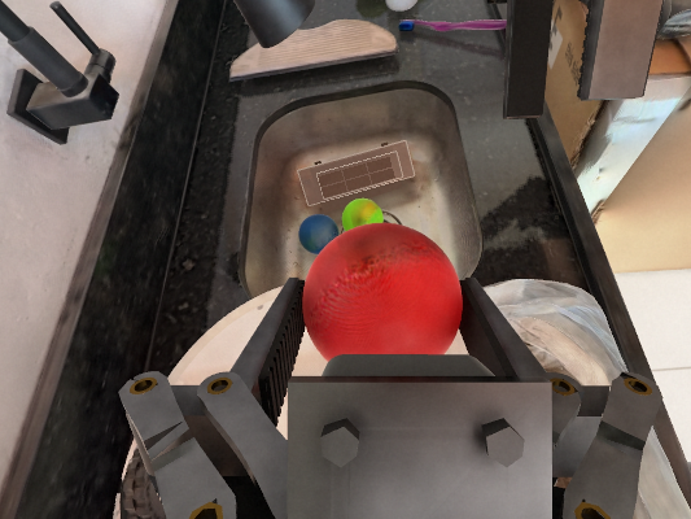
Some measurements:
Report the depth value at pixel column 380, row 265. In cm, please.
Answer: Around 13.0cm.
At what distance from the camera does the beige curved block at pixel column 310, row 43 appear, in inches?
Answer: Approximately 24.7in.
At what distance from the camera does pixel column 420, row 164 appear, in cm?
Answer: It's roughly 68.2cm from the lens.
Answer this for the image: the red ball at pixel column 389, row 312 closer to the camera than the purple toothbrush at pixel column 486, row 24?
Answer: Yes
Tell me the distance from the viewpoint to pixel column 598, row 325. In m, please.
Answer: I'd estimate 0.319m.
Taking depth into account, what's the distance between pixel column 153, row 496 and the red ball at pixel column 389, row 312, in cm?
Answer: About 27.5cm apart.
